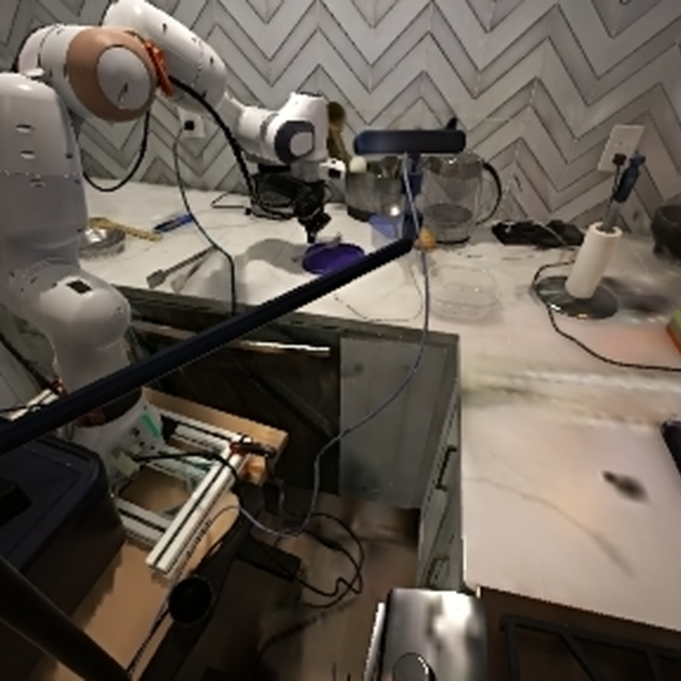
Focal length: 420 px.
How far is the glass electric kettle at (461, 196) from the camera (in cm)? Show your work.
Physical size: about 20.8 cm
Edges: (423, 196), (501, 196)
Size in pixels = 501 - 423 = 78 px
Depth = focal length * physical size / size in pixels = 420 * 20.8 / 78 = 112.0 cm
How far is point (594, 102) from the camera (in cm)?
110.9
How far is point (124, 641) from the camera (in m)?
0.618
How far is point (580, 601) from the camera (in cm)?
50.6
